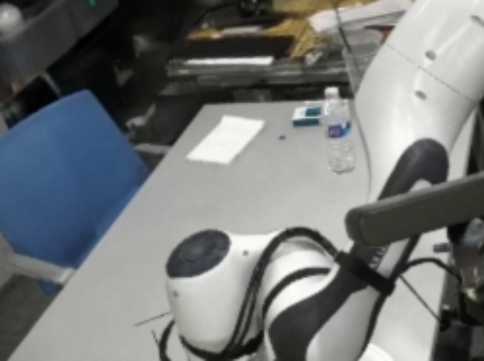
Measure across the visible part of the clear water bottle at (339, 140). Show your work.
Actual size ~ 17.1 cm
Endpoints: (332, 97), (344, 171)
Size in pixels = sqrt((344 - 332)**2 + (171 - 97)**2) = 75 px
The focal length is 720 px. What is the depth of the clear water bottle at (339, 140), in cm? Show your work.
Distance from the camera = focal length * actual size / size in pixels = 720 * 17.1 / 75 = 164.2 cm
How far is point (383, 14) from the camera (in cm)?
211.2
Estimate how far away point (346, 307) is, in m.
0.672
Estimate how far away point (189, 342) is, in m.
0.757
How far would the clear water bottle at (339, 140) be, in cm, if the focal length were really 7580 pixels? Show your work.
Distance from the camera = focal length * actual size / size in pixels = 7580 * 17.1 / 75 = 1728.2 cm
